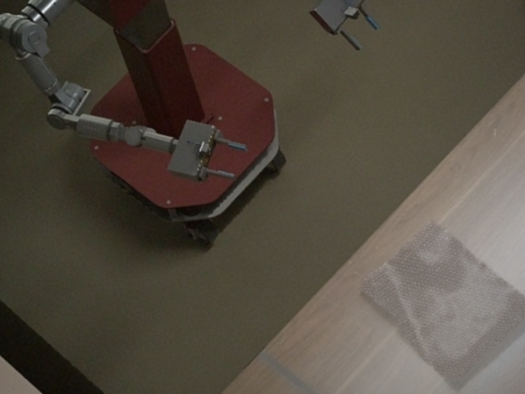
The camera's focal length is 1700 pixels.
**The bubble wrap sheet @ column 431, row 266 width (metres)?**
0.37 m

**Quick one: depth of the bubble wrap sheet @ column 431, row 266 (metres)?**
4.34 m

